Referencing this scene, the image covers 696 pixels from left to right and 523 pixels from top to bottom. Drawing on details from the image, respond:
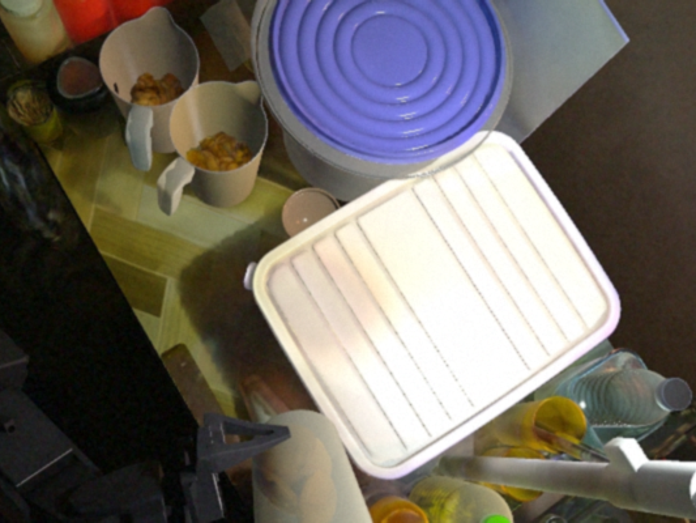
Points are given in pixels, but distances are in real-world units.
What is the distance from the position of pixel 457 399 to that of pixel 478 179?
263 mm

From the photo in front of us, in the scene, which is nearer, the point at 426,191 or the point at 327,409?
the point at 327,409

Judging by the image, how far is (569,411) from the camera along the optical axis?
87.3 centimetres

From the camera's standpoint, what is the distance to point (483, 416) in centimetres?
85.5

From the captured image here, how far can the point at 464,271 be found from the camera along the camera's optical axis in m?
0.90

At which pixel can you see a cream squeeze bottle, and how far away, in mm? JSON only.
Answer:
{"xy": [50, 42], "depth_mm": 895}

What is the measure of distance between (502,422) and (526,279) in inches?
7.39

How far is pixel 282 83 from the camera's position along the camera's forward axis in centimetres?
78.8

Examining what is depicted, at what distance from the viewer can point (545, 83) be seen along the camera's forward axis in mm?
857

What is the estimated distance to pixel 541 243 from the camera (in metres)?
0.92

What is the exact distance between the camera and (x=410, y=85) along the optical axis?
0.82m

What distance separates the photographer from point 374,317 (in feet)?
2.85

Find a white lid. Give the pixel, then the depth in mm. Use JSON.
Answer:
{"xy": [498, 264], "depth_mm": 901}

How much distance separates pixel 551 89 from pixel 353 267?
299 mm

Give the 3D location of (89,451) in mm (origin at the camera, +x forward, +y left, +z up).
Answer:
(1625, 548, -403)

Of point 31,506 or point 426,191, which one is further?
point 426,191

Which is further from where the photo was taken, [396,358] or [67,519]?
[396,358]

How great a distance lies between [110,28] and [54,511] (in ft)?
1.91

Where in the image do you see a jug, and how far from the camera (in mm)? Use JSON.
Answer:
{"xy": [227, 190], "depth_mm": 919}

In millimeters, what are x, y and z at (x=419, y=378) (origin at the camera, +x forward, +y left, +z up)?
(862, -81, -132)
